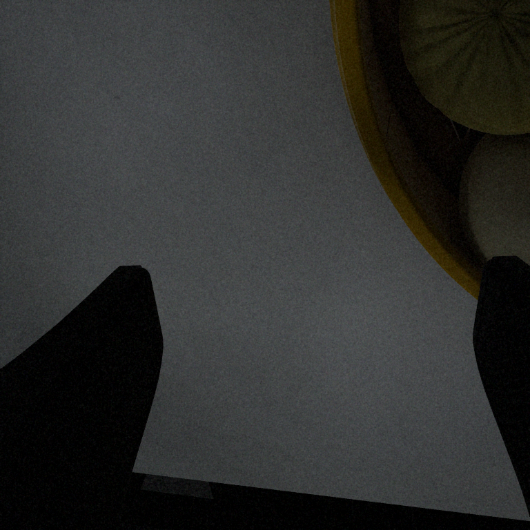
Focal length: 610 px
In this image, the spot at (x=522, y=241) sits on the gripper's right.
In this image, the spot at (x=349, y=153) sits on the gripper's right.
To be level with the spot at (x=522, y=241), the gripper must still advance 3.3 cm.
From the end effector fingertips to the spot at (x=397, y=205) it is 4.4 cm.
